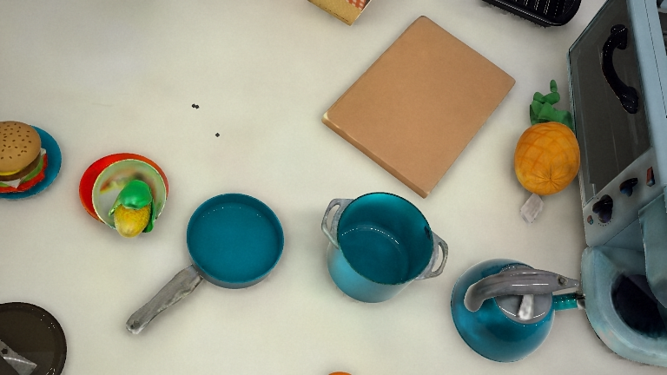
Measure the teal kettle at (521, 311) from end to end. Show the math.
Real size ≈ 11.7 cm
Edges: (479, 262), (545, 339)
Size in pixels = √((545 - 479)² + (339 - 262)²) = 101 px
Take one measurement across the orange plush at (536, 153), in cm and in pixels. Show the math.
Real size ≈ 8.3 cm
Edges: (514, 156), (579, 148)
Size in pixels = √((579 - 514)² + (156 - 148)²) = 65 px
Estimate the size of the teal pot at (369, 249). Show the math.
Real size ≈ 13.3 cm
Edges: (326, 255), (438, 236)
Size in pixels = √((438 - 326)² + (255 - 236)²) = 114 px
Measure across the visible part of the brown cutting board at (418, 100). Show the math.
Real size ≈ 17.5 cm
Edges: (371, 64), (470, 141)
Size in pixels = √((470 - 371)² + (141 - 64)²) = 125 px
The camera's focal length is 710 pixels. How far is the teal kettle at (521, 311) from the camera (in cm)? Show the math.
Distance from the camera = focal length · real size / size in pixels = 710 · 11.7 / 101 = 82.2 cm
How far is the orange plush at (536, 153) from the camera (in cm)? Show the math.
Distance from the camera = focal length · real size / size in pixels = 710 · 8.3 / 65 = 90.7 cm
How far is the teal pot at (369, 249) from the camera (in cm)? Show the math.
Distance from the camera = focal length · real size / size in pixels = 710 · 13.3 / 114 = 82.8 cm
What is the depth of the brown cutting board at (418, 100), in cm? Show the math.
Distance from the camera = focal length · real size / size in pixels = 710 · 17.5 / 125 = 99.4 cm
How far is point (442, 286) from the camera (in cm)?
88.9
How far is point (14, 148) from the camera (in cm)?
77.9
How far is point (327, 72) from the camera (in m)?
1.000
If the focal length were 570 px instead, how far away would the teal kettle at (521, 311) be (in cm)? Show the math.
Distance from the camera = focal length · real size / size in pixels = 570 · 11.7 / 101 = 66.0 cm
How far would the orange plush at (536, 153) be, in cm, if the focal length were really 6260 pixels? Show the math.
Distance from the camera = focal length · real size / size in pixels = 6260 · 8.3 / 65 = 799.4 cm
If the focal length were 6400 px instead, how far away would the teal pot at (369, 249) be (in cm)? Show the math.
Distance from the camera = focal length · real size / size in pixels = 6400 · 13.3 / 114 = 746.7 cm
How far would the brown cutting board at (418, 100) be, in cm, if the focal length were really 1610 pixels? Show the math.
Distance from the camera = focal length · real size / size in pixels = 1610 · 17.5 / 125 = 225.4 cm
